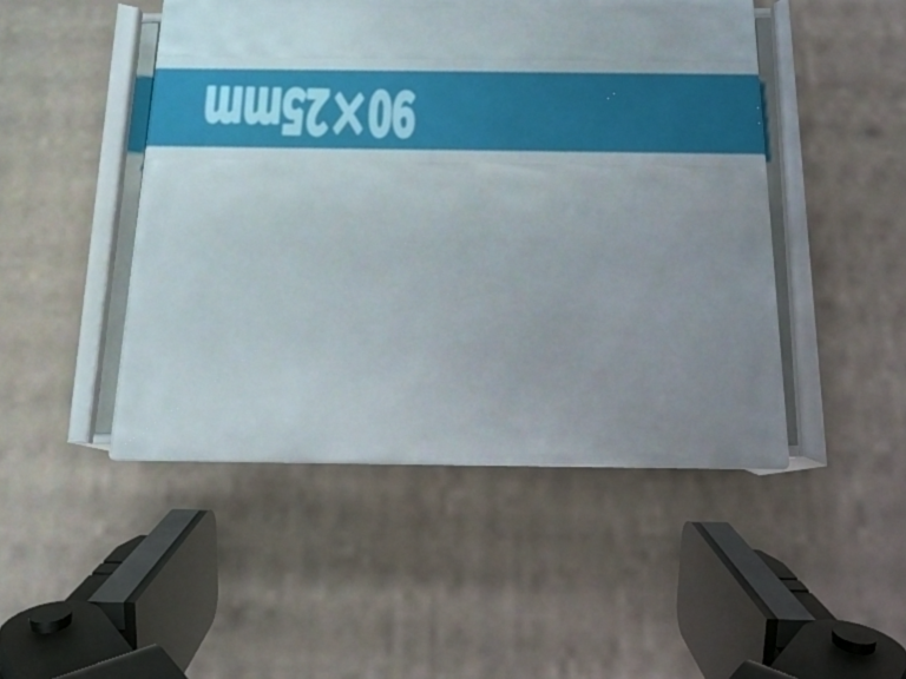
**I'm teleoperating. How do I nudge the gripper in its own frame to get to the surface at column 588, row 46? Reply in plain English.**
28 millimeters right, 97 millimeters up and 22 millimeters forward in the hand's frame.

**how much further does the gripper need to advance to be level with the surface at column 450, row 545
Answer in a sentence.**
It's 16 millimeters.

